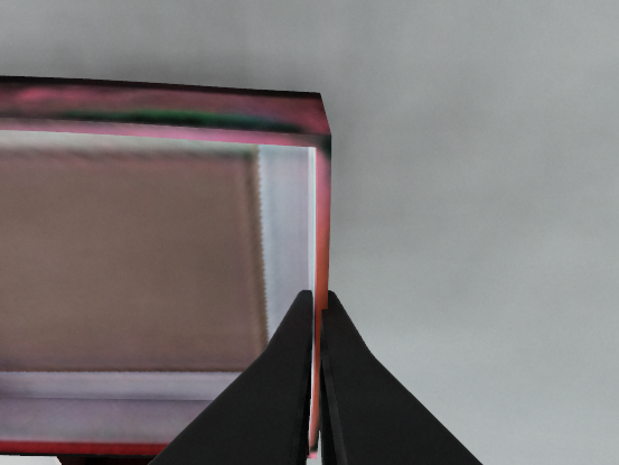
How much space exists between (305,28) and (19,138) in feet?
0.227

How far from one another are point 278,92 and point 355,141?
53 mm

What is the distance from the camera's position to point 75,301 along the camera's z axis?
13.0 centimetres

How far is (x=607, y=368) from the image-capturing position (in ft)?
0.693

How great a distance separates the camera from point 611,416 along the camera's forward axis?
0.785 feet

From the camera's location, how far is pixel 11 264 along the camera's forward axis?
0.121 m

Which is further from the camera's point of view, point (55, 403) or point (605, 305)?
point (605, 305)

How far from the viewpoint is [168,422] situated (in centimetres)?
15.6

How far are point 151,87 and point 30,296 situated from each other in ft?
0.250

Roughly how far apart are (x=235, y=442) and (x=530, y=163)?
121 millimetres

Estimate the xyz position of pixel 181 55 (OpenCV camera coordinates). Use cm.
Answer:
(-3.3, -4.6, 12.3)

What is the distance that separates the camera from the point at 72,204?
0.108 m

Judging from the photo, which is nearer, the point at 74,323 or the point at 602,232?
the point at 74,323

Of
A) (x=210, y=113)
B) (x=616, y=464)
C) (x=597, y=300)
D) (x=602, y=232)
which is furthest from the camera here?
(x=616, y=464)

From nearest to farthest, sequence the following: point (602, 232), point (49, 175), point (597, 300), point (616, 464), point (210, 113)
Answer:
point (210, 113) < point (49, 175) < point (602, 232) < point (597, 300) < point (616, 464)

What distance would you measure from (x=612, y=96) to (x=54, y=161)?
0.460 feet

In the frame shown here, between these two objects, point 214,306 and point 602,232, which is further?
point 602,232

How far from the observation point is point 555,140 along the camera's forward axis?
136 mm

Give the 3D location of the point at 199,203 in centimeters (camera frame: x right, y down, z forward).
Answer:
(-2.5, -0.7, 10.6)

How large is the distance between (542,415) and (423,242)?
0.141 meters

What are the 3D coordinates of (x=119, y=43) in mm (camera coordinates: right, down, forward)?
(-49, -49, 121)

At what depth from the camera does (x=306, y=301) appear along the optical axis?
0.105 metres

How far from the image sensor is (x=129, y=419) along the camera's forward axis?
15.7cm
